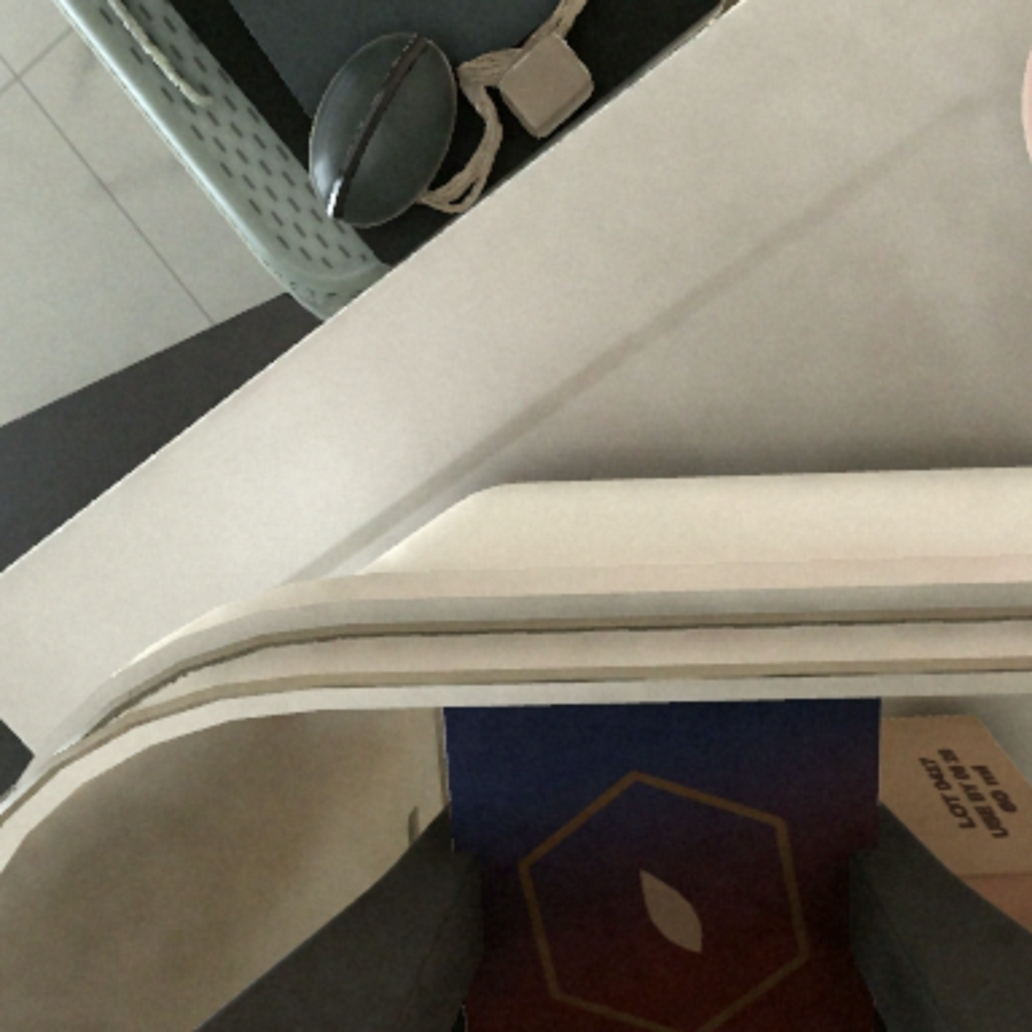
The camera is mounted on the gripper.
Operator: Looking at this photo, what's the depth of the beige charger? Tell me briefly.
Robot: The beige charger appears at a camera distance of 434 mm.
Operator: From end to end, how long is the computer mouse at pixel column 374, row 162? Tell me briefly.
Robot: Along its longest axis, the computer mouse at pixel column 374, row 162 measures 96 mm.
